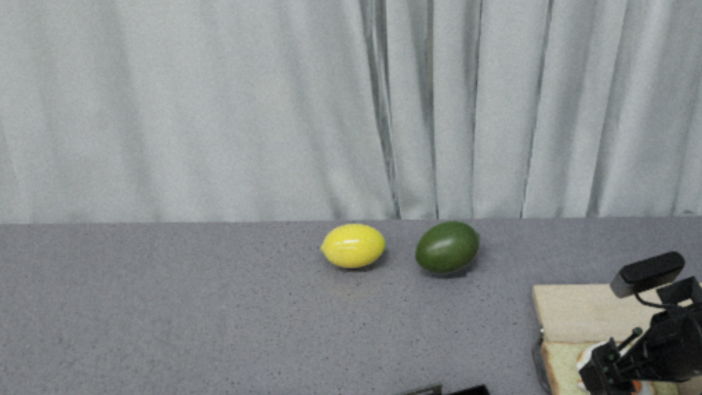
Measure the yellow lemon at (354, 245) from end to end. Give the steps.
Physical span ~ 8.4 cm
Opposite edges: (321, 245), (386, 245)
Span in the image = 386 - 321 = 65 px
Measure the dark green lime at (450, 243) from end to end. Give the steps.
Physical span ~ 8.2 cm
Opposite edges: (424, 270), (470, 225)
Span in the image = sqrt((470 - 424)**2 + (270 - 225)**2) = 64 px
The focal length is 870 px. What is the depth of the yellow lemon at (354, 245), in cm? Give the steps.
Depth = focal length * physical span / span in the image = 870 * 8.4 / 65 = 112.4 cm
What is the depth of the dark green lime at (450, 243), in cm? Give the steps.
Depth = focal length * physical span / span in the image = 870 * 8.2 / 64 = 111.5 cm
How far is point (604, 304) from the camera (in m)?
1.065
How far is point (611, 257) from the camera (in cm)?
115.8
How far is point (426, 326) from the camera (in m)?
1.057
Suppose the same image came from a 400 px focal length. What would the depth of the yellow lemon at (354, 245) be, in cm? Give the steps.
Depth = focal length * physical span / span in the image = 400 * 8.4 / 65 = 51.7 cm
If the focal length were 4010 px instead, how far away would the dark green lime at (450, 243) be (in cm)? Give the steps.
Depth = focal length * physical span / span in the image = 4010 * 8.2 / 64 = 513.8 cm
